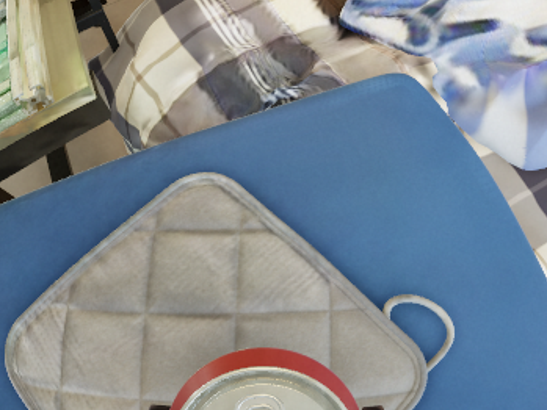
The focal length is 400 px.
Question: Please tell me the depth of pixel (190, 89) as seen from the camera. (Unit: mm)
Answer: 497 mm.

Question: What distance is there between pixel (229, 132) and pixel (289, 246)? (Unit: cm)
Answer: 9.8 cm.

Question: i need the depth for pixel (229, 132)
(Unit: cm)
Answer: 28.4 cm.

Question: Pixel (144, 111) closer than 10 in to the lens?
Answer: No.

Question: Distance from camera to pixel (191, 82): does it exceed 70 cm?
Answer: No.

